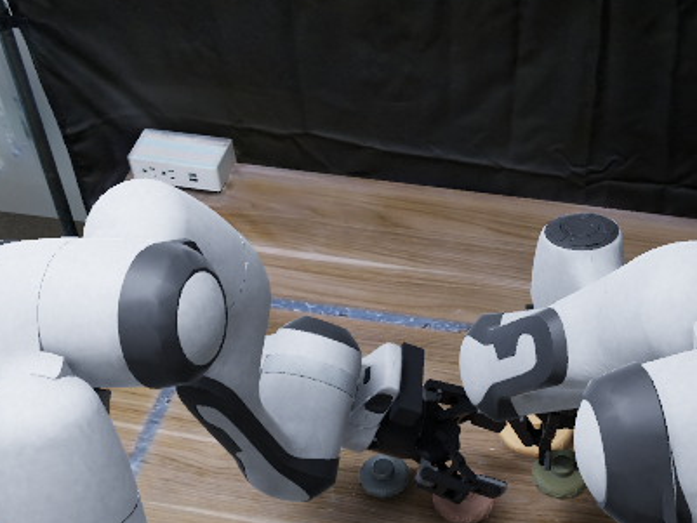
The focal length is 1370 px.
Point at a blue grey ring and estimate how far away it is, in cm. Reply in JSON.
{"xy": [385, 478], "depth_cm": 164.4}
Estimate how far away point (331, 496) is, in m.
1.658
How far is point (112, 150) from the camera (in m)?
2.067
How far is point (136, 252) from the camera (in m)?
0.971
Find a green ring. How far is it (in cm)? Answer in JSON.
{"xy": [562, 485], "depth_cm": 152.4}
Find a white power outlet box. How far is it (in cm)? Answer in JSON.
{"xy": [205, 158], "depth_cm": 199.0}
